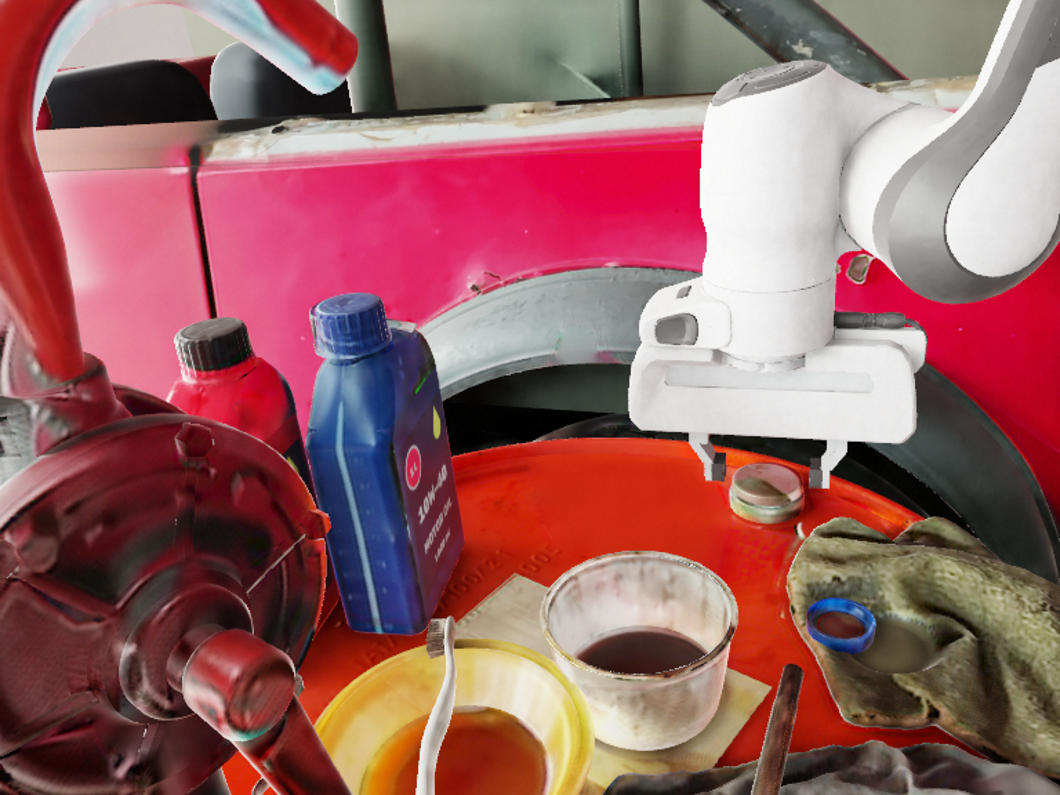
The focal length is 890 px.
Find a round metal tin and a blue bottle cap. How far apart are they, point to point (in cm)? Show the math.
Round metal tin: at (783, 512), depth ≈ 67.7 cm
Blue bottle cap: at (857, 635), depth ≈ 55.3 cm
Gap across the image ≈ 6.1 cm
Depth gap = 67.7 - 55.3 = 12.4 cm
Total distance = √(gap across the image² + depth gap²) = √(6.1² + 12.4²) = 13.8 cm
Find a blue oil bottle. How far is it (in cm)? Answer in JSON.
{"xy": [416, 545], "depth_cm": 58.7}
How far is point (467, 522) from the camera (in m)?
0.728
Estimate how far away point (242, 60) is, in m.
1.880
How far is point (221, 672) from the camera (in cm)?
24.8
